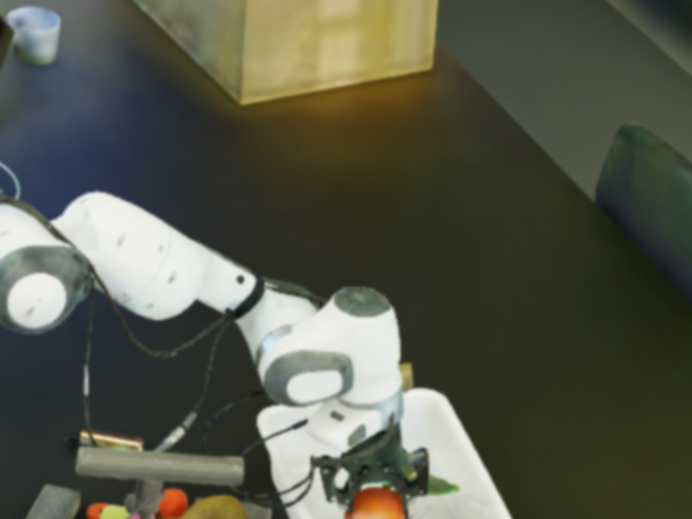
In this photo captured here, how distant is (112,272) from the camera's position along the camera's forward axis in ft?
11.53

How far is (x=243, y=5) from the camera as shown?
4.91 metres

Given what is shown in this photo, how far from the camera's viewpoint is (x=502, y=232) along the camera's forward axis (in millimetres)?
4700

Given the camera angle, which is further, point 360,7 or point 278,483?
point 360,7

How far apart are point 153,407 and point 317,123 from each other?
0.87m

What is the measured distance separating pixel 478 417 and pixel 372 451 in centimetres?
57.1

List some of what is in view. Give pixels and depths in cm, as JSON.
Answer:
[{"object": "small container", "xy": [41, 38], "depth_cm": 502.5}]

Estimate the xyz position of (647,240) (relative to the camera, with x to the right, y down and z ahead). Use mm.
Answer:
(477, -30, 4731)

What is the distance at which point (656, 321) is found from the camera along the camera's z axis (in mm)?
4515

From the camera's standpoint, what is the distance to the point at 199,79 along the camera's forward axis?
16.570 ft

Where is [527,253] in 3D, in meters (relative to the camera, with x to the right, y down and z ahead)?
(0.282, -0.010, 4.654)

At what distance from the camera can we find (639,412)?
4306 millimetres

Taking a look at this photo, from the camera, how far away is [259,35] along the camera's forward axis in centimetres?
493.8

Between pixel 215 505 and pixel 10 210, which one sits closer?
pixel 10 210

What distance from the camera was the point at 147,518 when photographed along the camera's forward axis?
10.574 ft

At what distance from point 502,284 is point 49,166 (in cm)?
76.2

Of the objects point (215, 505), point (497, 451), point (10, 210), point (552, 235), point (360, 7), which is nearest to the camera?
point (10, 210)

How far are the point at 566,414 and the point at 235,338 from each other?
0.50m
